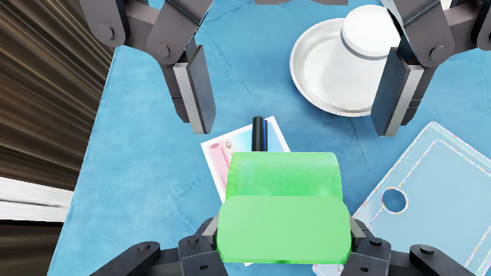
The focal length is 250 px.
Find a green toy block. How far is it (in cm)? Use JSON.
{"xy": [303, 217], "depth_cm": 11.4}
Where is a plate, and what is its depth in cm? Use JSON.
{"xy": [306, 72], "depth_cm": 31.0}
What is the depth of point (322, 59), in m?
0.32
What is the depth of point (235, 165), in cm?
14.1
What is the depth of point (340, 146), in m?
0.28
